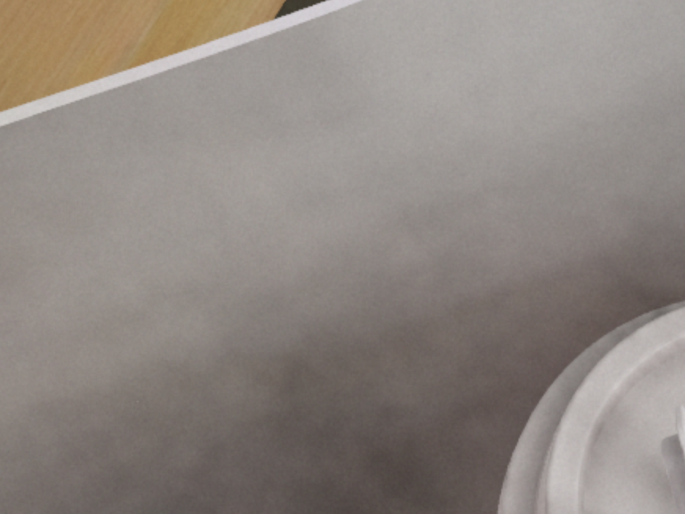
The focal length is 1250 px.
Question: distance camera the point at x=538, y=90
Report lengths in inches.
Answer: 6.5 in.

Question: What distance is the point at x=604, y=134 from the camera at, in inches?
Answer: Maybe 7.4 in.

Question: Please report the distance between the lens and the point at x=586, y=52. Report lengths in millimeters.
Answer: 160 mm from the camera.

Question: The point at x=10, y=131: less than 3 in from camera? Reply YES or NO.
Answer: NO

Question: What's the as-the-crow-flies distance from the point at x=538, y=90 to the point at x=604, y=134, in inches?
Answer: It comes to 1.1 in.

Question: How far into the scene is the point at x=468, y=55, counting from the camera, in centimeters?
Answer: That's 14.8 cm.

